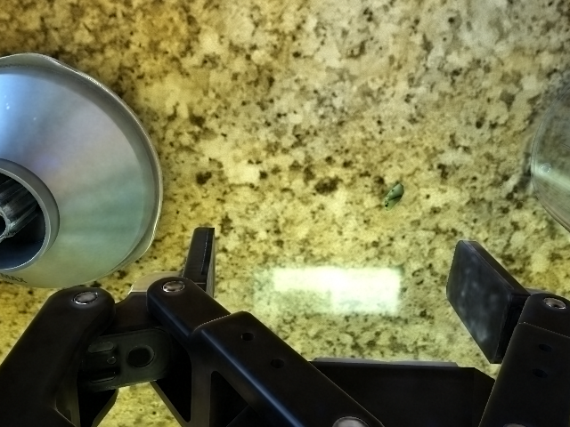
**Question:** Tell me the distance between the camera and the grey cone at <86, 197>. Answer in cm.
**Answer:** 25.0cm.

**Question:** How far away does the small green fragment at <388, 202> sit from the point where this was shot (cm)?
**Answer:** 32.2cm.

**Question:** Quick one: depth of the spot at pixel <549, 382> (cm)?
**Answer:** 8.5cm.

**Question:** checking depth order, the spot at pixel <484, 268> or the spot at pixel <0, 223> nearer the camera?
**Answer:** The spot at pixel <484, 268>.

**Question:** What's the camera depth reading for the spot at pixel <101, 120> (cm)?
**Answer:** 25.5cm.

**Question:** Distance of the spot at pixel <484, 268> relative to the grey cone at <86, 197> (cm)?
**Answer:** 19.2cm.

